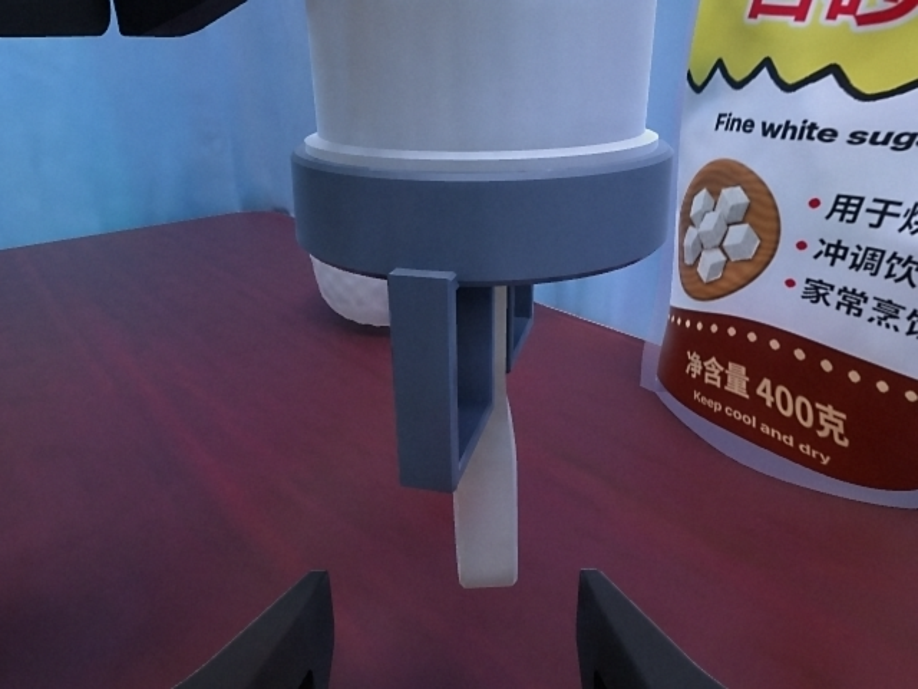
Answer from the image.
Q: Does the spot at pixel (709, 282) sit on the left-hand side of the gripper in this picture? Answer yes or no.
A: no
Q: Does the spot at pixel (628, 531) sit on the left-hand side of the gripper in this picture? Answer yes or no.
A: no
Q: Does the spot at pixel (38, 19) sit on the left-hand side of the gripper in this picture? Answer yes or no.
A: yes
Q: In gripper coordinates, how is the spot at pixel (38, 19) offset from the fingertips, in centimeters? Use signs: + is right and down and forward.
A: (-6.1, -8.7, 2.3)
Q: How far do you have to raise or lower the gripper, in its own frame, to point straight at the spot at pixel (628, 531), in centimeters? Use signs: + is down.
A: 6.4
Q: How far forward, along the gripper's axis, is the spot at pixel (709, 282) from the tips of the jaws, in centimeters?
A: 16.7
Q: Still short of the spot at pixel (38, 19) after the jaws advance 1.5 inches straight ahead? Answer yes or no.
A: no
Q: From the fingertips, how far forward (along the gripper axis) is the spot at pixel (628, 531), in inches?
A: 3.9
